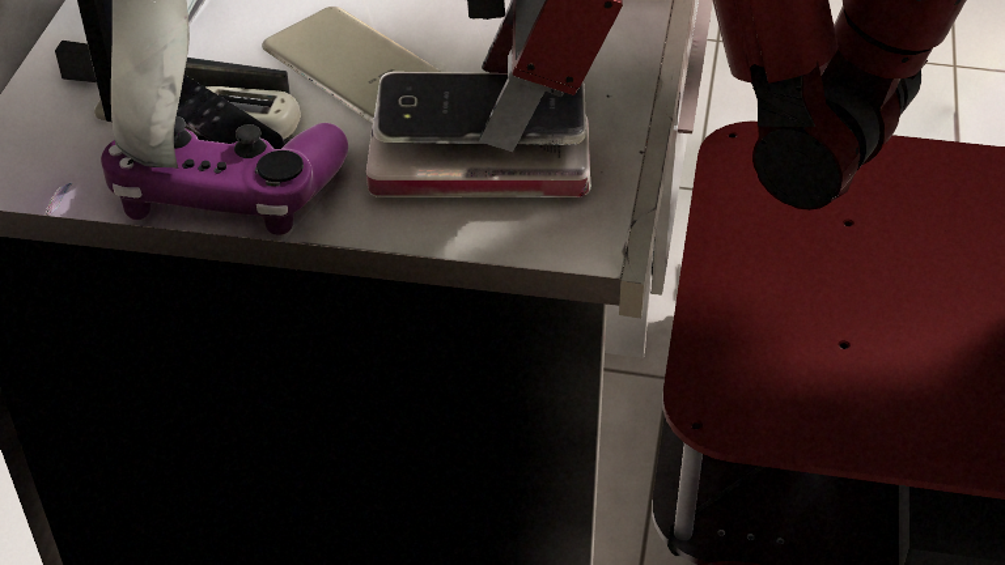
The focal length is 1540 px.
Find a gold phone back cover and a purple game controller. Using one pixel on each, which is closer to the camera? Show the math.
Gold phone back cover: pixel (318, 47), depth ≈ 119.0 cm
Purple game controller: pixel (242, 190), depth ≈ 101.3 cm
Compare the depths: 101.3 < 119.0
Closer to the camera: purple game controller
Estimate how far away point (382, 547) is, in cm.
127.1
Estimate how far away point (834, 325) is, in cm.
164.1
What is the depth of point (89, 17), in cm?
100.4
